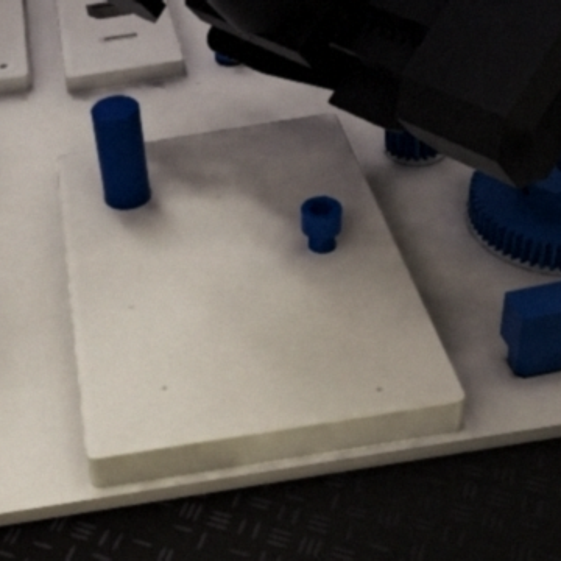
In this image, is the blue peg at (131,165) narrower than 4 cm? Reply YES or NO.
Answer: YES.
What size is the blue peg at (131,165) along its longest edge? A rough figure will do.
Answer: I'd put the blue peg at (131,165) at 4 cm.
What is the longest dimension of the small blue fastener at (315,215)? A rough figure will do.
Answer: 2 cm, roughly.
